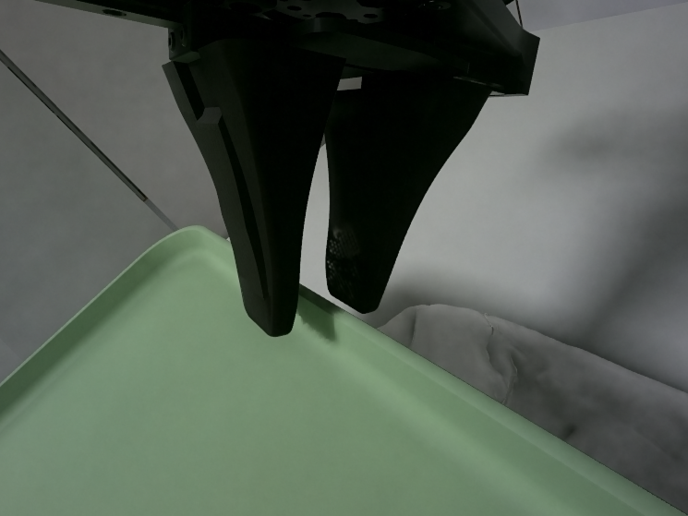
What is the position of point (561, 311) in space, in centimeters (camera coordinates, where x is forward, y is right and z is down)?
(22.9, 11.9, 2.9)

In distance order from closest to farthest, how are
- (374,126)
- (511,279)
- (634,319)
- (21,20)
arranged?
(374,126) → (634,319) → (511,279) → (21,20)

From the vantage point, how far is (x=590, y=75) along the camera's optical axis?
0.363 meters

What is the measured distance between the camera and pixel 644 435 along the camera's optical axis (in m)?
0.162

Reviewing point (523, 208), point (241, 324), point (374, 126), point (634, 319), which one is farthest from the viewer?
point (523, 208)

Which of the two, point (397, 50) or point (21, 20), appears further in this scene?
point (21, 20)

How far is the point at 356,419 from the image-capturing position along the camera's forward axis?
0.103 meters

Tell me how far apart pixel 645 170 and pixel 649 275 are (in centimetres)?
8.6

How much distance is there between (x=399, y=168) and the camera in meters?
0.111

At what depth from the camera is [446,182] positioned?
1.163 feet

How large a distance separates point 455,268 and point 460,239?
28 mm

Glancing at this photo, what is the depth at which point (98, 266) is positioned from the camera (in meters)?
0.409

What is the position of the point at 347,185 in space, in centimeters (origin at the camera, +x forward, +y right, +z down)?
(13.0, 0.1, -2.4)

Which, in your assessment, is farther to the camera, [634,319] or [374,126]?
[634,319]

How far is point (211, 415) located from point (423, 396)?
0.073m

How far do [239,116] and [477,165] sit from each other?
31.0 centimetres

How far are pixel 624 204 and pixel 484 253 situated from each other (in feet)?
0.277

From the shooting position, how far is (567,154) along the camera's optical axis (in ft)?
1.016

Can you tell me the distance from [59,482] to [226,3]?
0.167 metres

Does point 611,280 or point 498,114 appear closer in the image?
point 611,280

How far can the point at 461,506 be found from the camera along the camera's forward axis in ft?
0.264

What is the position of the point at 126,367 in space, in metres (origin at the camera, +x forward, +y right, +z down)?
(0.167, -0.096, 0.048)

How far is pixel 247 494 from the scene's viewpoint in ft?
0.334
